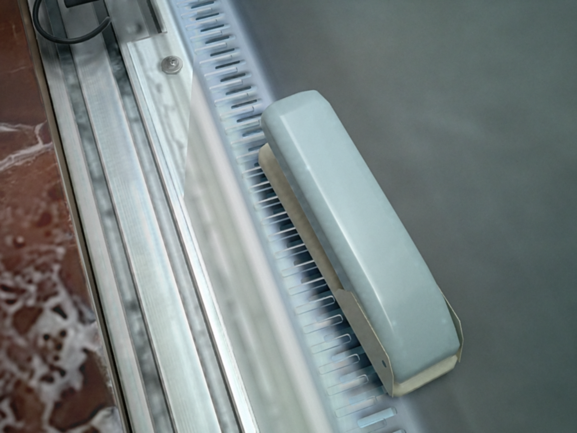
deeper of the light blue stapler at pixel x=386, y=257 and the spot at x=189, y=214: spot at x=189, y=214
Distance (the light blue stapler at pixel x=386, y=257, the spot at x=228, y=182) (cm): 11.4
the spot at x=345, y=410 distance from the spot at x=550, y=208 (cm): 16.6
lens-to-spot at x=352, y=27 distance (cm): 42.1
